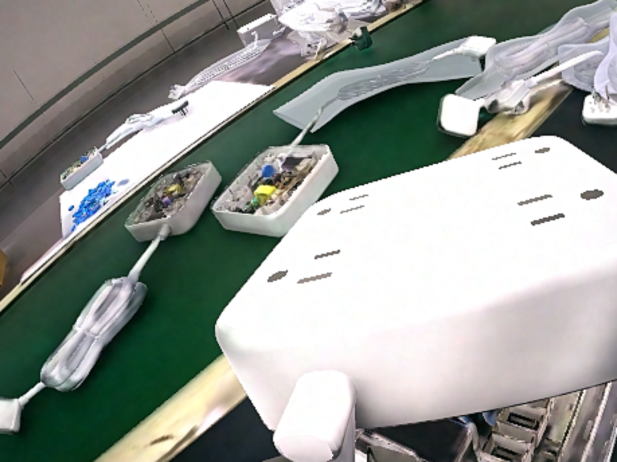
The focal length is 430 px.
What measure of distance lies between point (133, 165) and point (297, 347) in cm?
72.1

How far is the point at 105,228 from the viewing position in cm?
58.3

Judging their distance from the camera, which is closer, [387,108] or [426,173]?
[426,173]

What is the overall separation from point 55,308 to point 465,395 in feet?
1.77

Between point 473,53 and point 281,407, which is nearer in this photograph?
point 281,407

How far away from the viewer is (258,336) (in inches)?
3.20

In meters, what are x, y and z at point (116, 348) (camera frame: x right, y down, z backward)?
(-0.179, 0.108, -0.367)

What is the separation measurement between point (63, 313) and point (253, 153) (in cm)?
30.8

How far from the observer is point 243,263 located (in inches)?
14.78

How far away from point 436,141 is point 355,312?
345mm

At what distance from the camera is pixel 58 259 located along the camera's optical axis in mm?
581

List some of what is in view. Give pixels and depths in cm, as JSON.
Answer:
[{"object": "white power strip", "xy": [413, 339], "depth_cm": 7.1}, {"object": "white sheet", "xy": [137, 160], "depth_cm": 72.9}]

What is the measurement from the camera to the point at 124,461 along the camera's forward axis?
25.8 centimetres

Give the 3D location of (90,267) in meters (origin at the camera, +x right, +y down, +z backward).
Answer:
(-0.282, 0.048, -0.513)

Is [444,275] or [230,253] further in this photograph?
[230,253]

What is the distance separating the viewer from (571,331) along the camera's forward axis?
0.06 metres

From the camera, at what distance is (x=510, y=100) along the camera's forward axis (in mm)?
335

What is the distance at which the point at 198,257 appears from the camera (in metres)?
0.42
